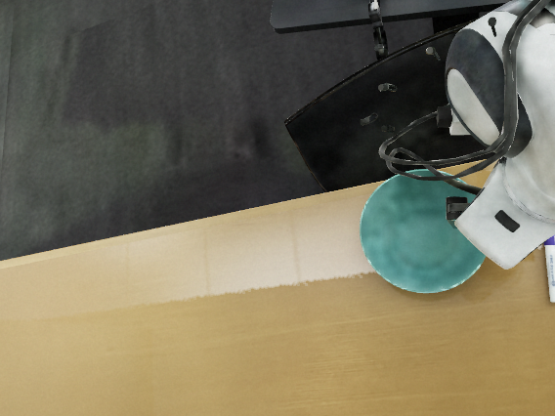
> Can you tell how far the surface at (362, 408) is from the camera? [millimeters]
682
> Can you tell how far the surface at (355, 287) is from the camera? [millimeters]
728
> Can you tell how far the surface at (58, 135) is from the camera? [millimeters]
2104
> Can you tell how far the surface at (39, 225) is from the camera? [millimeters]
2005
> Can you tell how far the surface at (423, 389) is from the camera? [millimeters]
664
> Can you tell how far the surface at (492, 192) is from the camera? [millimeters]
437
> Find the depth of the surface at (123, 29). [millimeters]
2142
